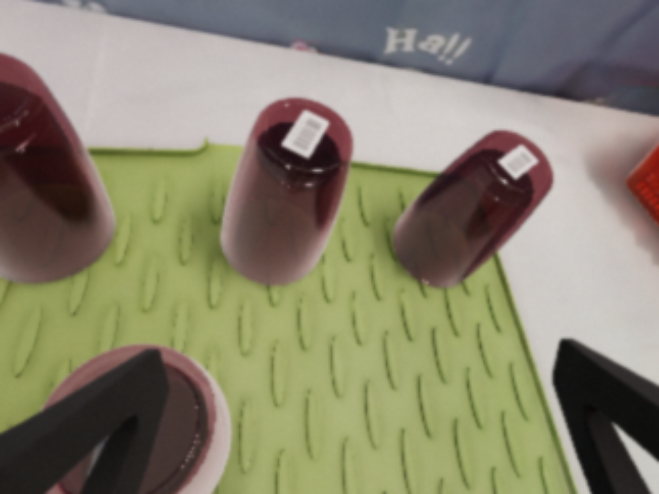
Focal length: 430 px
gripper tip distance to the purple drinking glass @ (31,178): 185 mm
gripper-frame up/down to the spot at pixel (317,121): up 26 mm
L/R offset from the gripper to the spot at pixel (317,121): left 22 mm
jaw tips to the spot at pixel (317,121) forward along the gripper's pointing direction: 151 mm
